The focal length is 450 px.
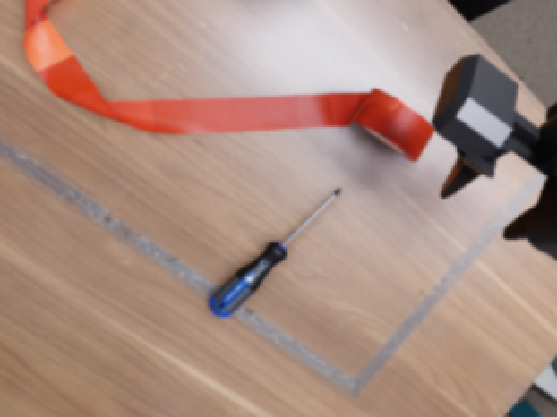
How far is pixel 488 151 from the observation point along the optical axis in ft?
0.815

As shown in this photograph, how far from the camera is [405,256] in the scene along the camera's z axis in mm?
589

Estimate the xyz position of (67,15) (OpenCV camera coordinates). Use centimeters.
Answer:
(-21.5, -20.8, 54.2)

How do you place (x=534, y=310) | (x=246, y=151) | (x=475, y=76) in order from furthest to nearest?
(x=534, y=310)
(x=246, y=151)
(x=475, y=76)

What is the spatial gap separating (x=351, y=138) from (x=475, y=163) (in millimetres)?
305

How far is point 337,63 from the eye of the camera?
544 millimetres

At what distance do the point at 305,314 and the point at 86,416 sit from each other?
0.947ft

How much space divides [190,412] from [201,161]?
0.323 meters

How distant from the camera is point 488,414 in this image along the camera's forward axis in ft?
2.078

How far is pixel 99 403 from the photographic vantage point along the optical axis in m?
0.627

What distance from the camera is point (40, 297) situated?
0.602m

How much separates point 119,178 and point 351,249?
0.287m

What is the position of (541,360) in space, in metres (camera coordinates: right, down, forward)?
(0.394, 0.229, 0.617)

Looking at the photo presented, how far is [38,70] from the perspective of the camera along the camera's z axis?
0.545 m

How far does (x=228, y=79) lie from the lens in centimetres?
55.1

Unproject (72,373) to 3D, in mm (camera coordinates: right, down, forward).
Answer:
(-235, 196, 619)

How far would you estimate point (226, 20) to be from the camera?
0.538 m

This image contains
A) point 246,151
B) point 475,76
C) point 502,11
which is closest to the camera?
point 475,76

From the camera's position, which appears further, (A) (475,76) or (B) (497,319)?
(B) (497,319)

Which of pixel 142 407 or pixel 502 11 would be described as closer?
pixel 142 407

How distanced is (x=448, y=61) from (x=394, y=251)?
256 millimetres

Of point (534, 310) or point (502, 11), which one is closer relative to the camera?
point (534, 310)

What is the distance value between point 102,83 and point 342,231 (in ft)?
1.054
